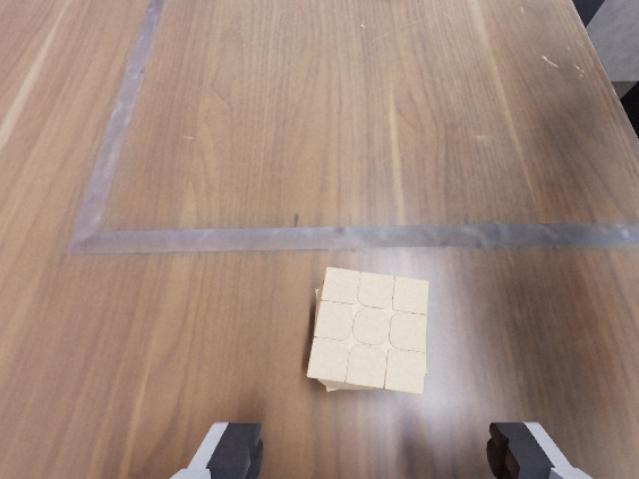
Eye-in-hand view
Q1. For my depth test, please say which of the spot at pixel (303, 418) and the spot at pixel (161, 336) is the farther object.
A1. the spot at pixel (161, 336)

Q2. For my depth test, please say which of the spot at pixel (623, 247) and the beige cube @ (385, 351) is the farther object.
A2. the spot at pixel (623, 247)

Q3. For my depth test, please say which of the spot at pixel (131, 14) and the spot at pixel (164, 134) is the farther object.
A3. the spot at pixel (131, 14)

